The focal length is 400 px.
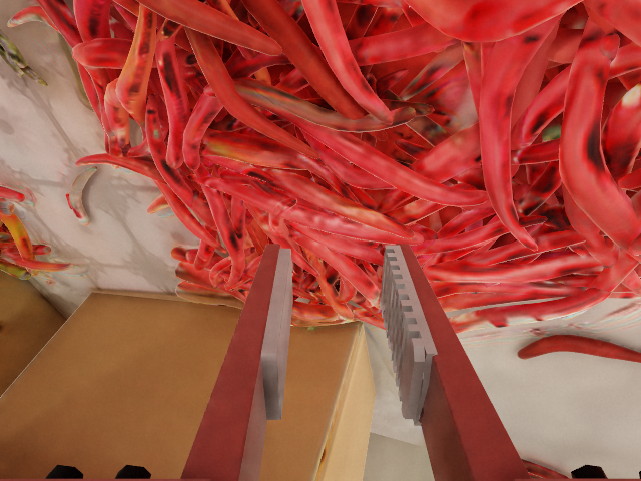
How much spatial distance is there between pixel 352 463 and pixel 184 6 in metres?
0.293

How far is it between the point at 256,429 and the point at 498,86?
111 mm

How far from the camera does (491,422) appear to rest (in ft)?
0.201

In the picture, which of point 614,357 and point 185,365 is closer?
point 614,357

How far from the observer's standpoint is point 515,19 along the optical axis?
3.77 inches

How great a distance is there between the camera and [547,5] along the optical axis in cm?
8.9

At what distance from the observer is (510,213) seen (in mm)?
148

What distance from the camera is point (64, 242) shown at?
328 mm

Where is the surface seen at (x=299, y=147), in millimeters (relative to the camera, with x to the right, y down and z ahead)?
(-8, -36, 155)

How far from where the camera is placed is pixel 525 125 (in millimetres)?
133

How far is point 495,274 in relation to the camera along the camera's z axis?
171mm

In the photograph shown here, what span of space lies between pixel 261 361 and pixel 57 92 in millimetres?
213

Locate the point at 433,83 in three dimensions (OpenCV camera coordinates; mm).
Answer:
(43, -59, 153)

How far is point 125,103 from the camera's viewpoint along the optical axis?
0.546 ft

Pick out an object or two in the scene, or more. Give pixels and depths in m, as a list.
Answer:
- red chili [246, 37]: 0.120 m

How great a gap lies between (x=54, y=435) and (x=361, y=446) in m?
0.219

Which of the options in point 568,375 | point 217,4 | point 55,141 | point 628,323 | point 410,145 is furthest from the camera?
point 568,375

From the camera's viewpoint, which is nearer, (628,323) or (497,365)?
(628,323)
